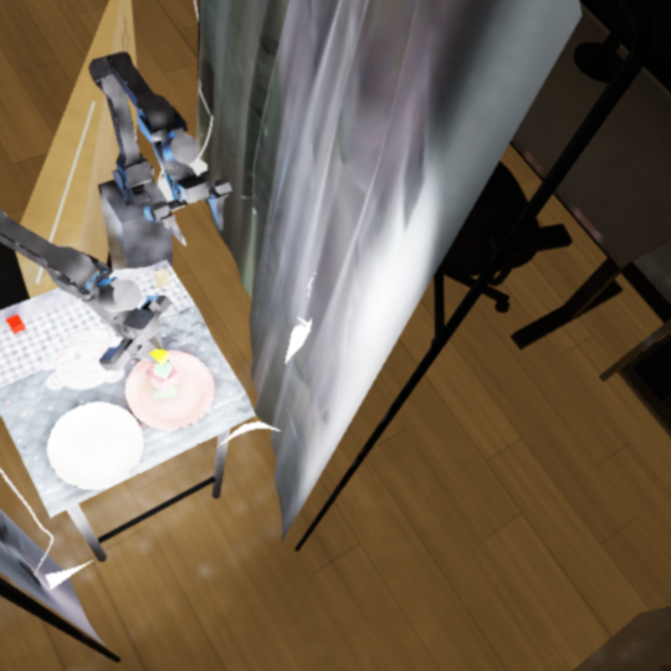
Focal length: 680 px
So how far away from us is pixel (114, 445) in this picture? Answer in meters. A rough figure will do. 1.5
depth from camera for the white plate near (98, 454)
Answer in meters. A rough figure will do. 1.5
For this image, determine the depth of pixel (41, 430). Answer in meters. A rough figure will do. 1.5
